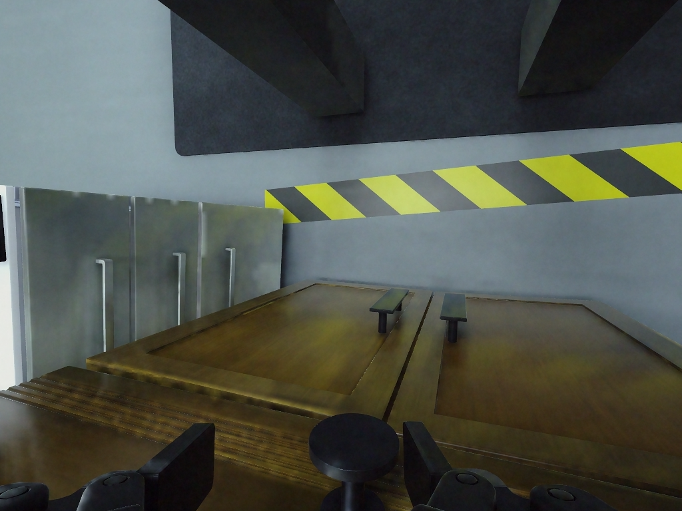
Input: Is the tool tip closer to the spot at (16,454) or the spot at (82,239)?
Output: spot at (16,454)
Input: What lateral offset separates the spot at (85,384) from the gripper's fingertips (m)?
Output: 0.22 to the left
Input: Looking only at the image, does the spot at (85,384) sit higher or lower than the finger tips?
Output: higher
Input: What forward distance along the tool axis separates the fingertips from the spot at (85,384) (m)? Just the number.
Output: 0.18
